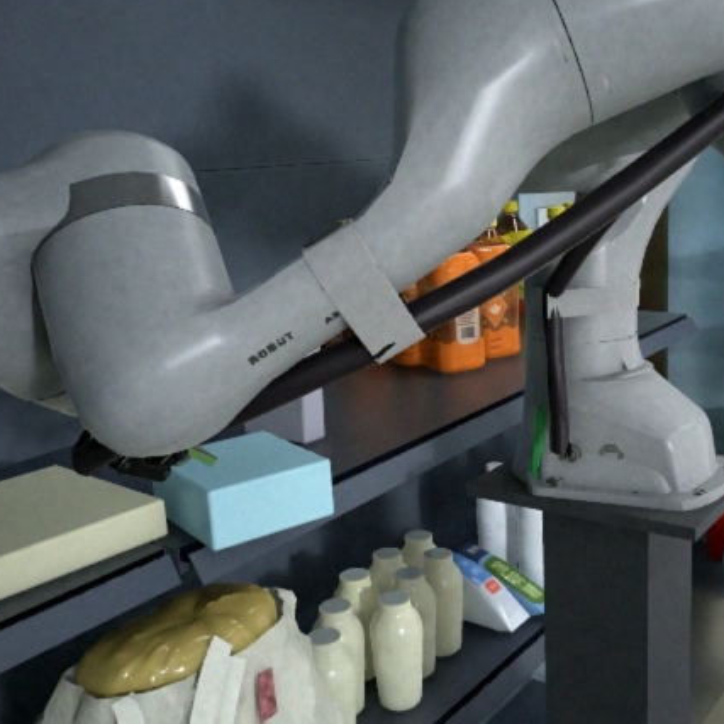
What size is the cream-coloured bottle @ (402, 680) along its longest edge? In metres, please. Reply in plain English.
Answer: Maybe 0.15 meters.
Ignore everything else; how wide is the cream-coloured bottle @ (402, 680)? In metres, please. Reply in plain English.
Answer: Maybe 0.06 meters.
